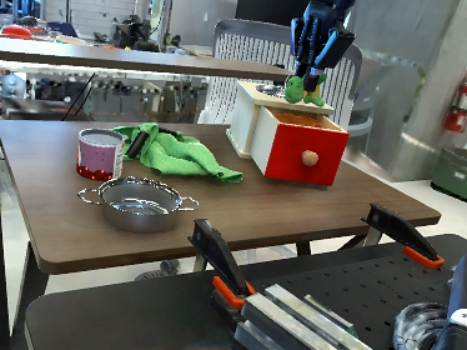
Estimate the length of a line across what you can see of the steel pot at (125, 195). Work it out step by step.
Physical size: about 11.7 cm
Edges: (102, 205), (199, 205)
Size in pixels = 199 - 102 = 97 px
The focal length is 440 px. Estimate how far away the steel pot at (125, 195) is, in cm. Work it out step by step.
Distance from the camera = focal length * physical size / size in pixels = 440 * 11.7 / 97 = 53.1 cm
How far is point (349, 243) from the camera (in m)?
0.835
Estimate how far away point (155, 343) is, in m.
0.345
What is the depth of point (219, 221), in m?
0.560
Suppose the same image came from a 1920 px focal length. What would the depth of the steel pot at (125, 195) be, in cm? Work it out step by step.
Distance from the camera = focal length * physical size / size in pixels = 1920 * 11.7 / 97 = 231.6 cm
